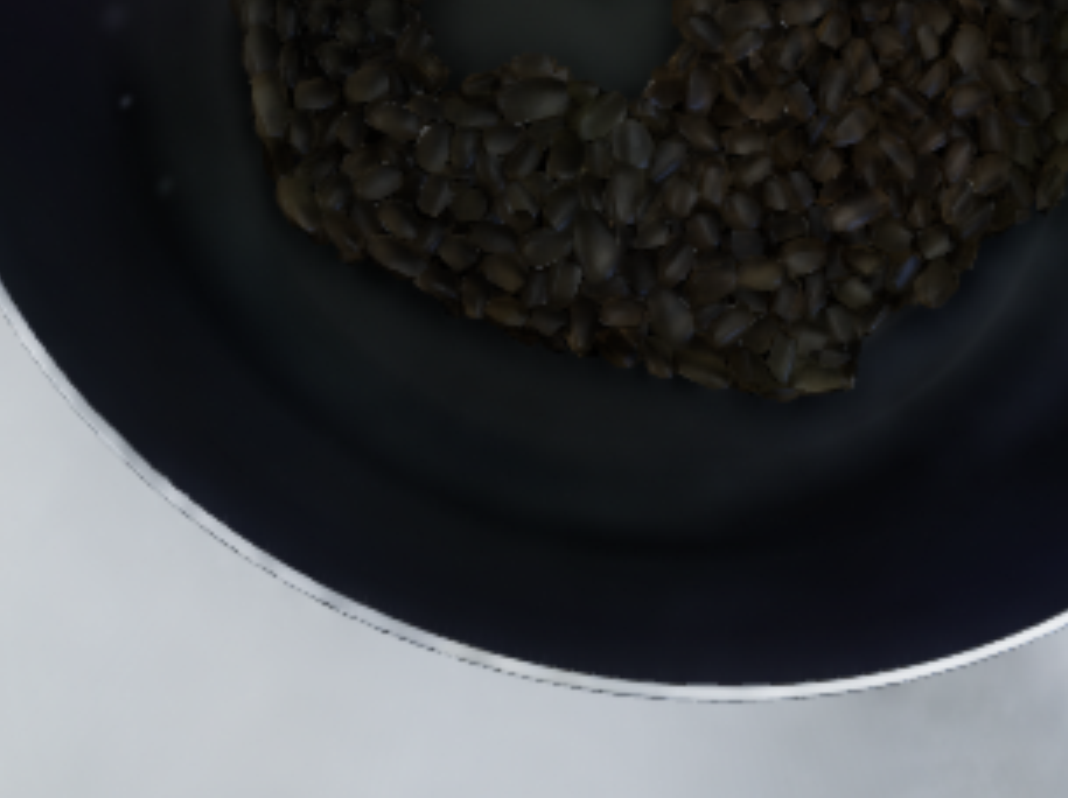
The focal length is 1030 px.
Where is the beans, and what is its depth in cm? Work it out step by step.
Position in the image: (604, 131)
Edge pixels: (607, 91), (607, 359)
Apparent size = 359 - 91 = 268 px
Physical size: about 5.7 cm
Distance from the camera = focal length * physical size / apparent size = 1030 * 5.7 / 268 = 21.9 cm
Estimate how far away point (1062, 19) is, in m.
0.224
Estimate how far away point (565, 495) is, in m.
0.211
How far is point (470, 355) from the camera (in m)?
0.221
